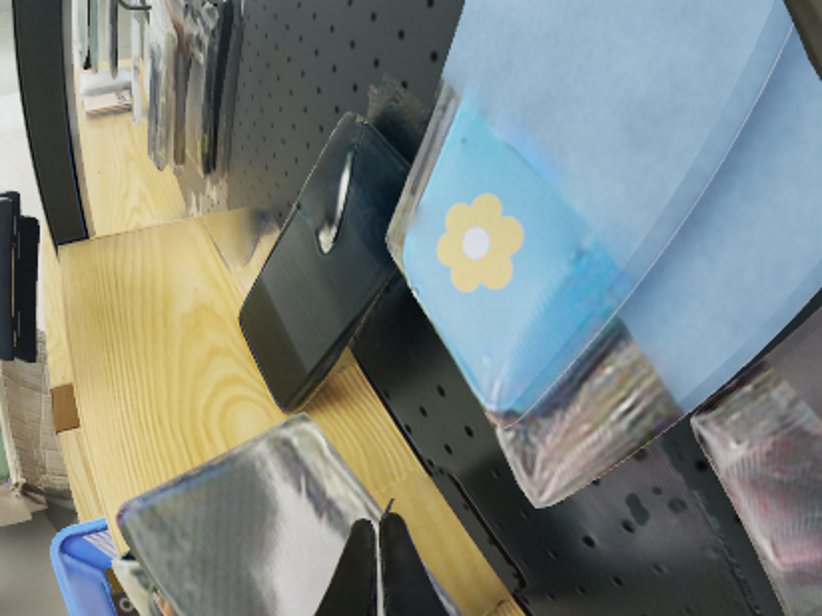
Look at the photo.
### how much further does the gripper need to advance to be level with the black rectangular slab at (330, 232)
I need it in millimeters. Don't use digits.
one hundred forty millimetres

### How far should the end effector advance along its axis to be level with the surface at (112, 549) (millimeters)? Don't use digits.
one hundred sixty-five millimetres

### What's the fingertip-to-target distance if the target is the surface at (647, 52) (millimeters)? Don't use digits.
one hundred eleven millimetres

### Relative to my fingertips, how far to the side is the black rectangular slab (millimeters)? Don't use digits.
left: twenty-one millimetres

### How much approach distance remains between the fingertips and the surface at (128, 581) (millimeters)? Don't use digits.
thirty-two millimetres

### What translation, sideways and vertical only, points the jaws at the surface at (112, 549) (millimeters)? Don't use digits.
left: two hundred sixty-three millimetres, down: two hundred ninety-three millimetres

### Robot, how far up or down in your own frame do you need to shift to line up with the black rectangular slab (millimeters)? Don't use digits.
up: thirty-three millimetres

